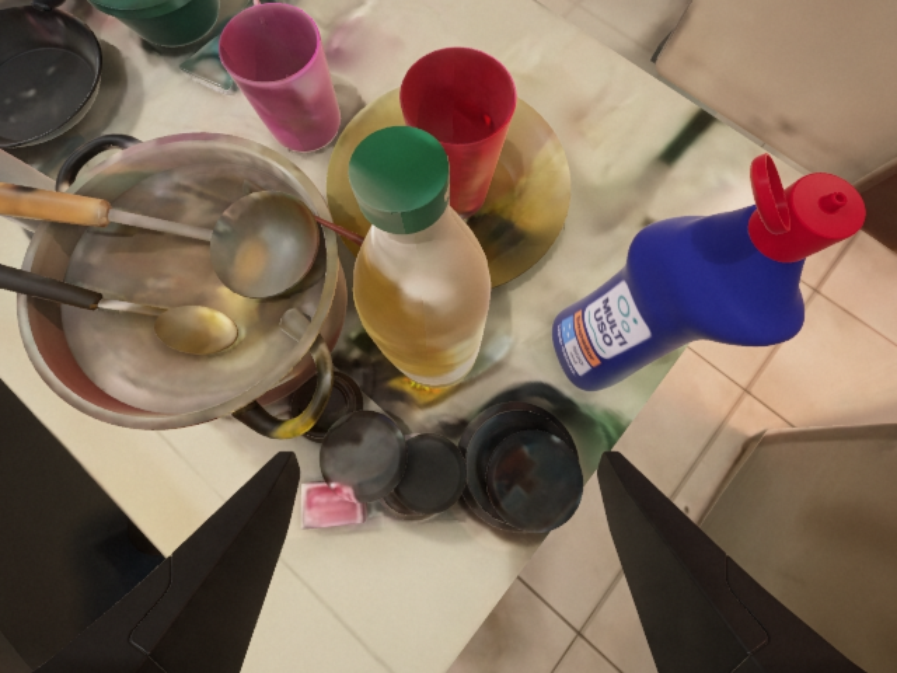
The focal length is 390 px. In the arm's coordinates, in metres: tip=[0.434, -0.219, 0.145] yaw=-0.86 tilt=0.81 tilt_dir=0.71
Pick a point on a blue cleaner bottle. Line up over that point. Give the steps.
Blue cleaner bottle: at (674, 262)
Spot straight below the gripper: (447, 439)
Offset right in the image ≈ 0.106 m
Offset up in the image ≈ 0.084 m
Image right, in the arm's axes = (cos(yaw), sin(yaw)) = (cos(-0.86), sin(-0.86)) = (0.652, -0.758)
Image up, in the arm's axes = (-sin(yaw), cos(yaw)) = (0.758, 0.652)
Move = offset right · image right + offset up · image up = 0.106 · (0.652, -0.758) + 0.084 · (0.758, 0.652) = (0.133, -0.026) m
Goal = tip + move = (0.434, -0.219) + (0.133, -0.026) = (0.567, -0.245) m
Length of the move = √(0.133² + (-0.026)²) = 0.136 m
Lined up before moving (within 0.02 m)? 0.136 ≥ 0.02, so no
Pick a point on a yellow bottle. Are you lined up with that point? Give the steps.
Yellow bottle: at (411, 302)
Spot straight below the gripper: (447, 439)
Offset right in the image ≈ -0.015 m
Offset up in the image ≈ 0.062 m
Image right, in the arm's axes = (cos(yaw), sin(yaw)) = (cos(-0.86), sin(-0.86)) = (0.652, -0.758)
Image up, in the arm's axes = (-sin(yaw), cos(yaw)) = (0.758, 0.652)
Move = offset right · image right + offset up · image up = -0.015 · (0.652, -0.758) + 0.062 · (0.758, 0.652) = (0.037, 0.052) m
Goal = tip + move = (0.434, -0.219) + (0.037, 0.052) = (0.471, -0.167) m
Length of the move = √(0.037² + 0.052²) = 0.064 m
Lined up (within 0.02 m)? 0.064 ≥ 0.02, so no
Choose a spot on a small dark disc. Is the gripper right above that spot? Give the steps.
Small dark disc: at (370, 442)
Spot straight below the gripper: (447, 439)
Offset right in the image ≈ -0.063 m
Offset up in the image ≈ -0.003 m
Image right, in the arm's axes = (cos(yaw), sin(yaw)) = (cos(-0.86), sin(-0.86)) = (0.652, -0.758)
Image up, in the arm's axes = (-sin(yaw), cos(yaw)) = (0.758, 0.652)
Move = offset right · image right + offset up · image up = -0.063 · (0.652, -0.758) + (-0.003) · (0.758, 0.652) = (-0.043, 0.046) m
Goal = tip + move = (0.434, -0.219) + (-0.043, 0.046) = (0.391, -0.173) m
Length of the move = √((-0.043)² + 0.046²) = 0.063 m
Lined up (within 0.02 m)? 0.063 ≥ 0.02, so no
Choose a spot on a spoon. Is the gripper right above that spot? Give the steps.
Spoon: at (178, 321)
Spot straight below the gripper: (447, 439)
Offset right in the image ≈ -0.197 m
Offset up in the image ≈ 0.084 m
Image right, in the arm's axes = (cos(yaw), sin(yaw)) = (cos(-0.86), sin(-0.86)) = (0.652, -0.758)
Image up, in the arm's axes = (-sin(yaw), cos(yaw)) = (0.758, 0.652)
Move = offset right · image right + offset up · image up = -0.197 · (0.652, -0.758) + 0.084 · (0.758, 0.652) = (-0.065, 0.204) m
Goal = tip + move = (0.434, -0.219) + (-0.065, 0.204) = (0.369, -0.015) m
Length of the move = √((-0.065)² + 0.204²) = 0.214 m
Lined up (within 0.02 m)? 0.214 ≥ 0.02, so no
